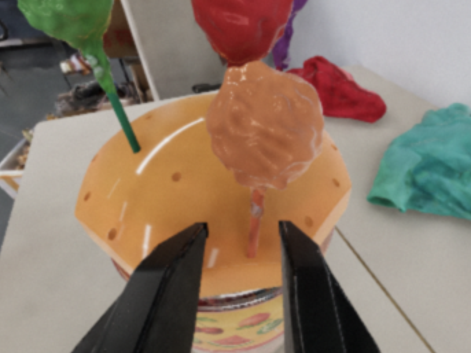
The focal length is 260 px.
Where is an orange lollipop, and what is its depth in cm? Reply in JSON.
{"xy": [245, 121], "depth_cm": 5.1}
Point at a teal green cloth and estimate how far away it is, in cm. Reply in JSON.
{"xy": [445, 144], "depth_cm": 38.1}
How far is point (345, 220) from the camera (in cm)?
37.6
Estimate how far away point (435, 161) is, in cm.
36.6
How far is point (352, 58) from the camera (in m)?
0.816
